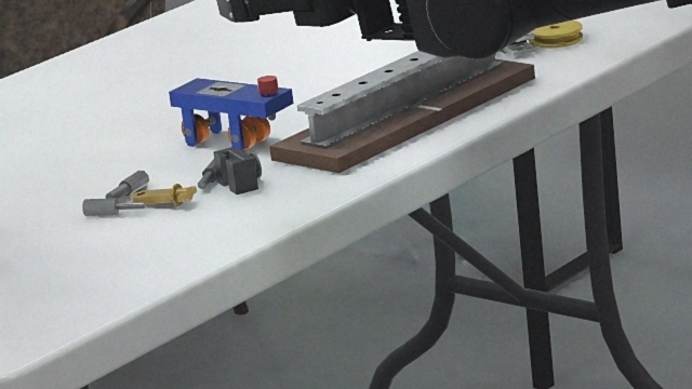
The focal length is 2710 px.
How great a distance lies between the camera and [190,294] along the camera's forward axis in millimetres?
2240

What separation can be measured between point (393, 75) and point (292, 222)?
0.813 feet

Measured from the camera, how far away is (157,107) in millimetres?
2707

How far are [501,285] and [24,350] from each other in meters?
1.04

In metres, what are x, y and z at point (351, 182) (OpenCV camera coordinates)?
(0.005, -0.011, 2.436)

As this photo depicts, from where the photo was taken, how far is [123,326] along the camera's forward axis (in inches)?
85.97

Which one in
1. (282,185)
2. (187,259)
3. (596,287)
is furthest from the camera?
(596,287)

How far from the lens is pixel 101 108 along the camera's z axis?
272.3 centimetres

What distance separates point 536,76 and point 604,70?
67mm

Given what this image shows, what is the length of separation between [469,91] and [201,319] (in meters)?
0.46

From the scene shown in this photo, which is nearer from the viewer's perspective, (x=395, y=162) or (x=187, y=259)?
(x=187, y=259)

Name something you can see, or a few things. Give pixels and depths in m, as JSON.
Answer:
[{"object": "golden bar", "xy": [152, 196], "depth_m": 2.422}, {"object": "stop", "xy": [241, 171], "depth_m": 2.429}, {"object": "thin pin", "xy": [94, 211], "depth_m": 2.415}, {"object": "blue wheeled block", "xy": [261, 96], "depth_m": 2.524}, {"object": "thick pin", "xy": [137, 176], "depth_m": 2.471}]

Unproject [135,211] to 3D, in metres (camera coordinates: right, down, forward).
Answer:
(-0.188, 0.015, 2.423)

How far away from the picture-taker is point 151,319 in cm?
220.8

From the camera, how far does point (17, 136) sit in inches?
104.91

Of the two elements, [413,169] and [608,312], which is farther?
[608,312]

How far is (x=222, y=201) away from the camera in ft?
7.95

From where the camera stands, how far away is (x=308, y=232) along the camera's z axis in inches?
92.40
